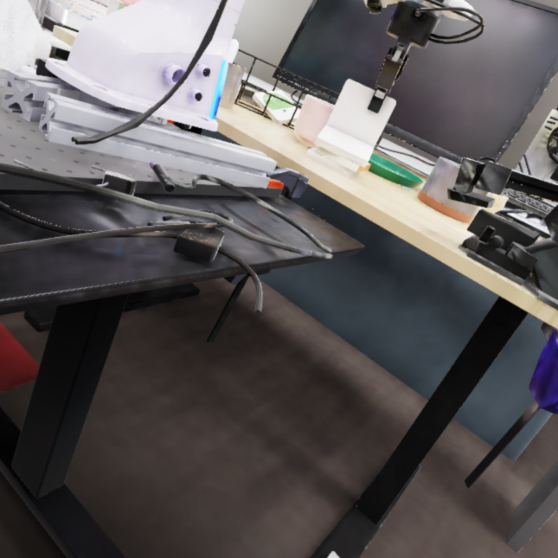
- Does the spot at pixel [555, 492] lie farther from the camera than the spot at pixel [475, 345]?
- Yes
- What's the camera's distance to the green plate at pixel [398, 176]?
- I'd say 106.6cm.
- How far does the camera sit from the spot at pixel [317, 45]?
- I'd estimate 154.1cm.
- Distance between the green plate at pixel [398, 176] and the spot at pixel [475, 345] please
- That's roughly 38.0cm.
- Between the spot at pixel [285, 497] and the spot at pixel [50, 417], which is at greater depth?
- I think the spot at pixel [285, 497].
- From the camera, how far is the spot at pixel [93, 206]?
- Approximately 45.9cm.
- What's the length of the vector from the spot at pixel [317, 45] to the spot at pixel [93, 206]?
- My estimate is 128.8cm.
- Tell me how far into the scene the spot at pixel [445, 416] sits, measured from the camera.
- 110.7cm or so.
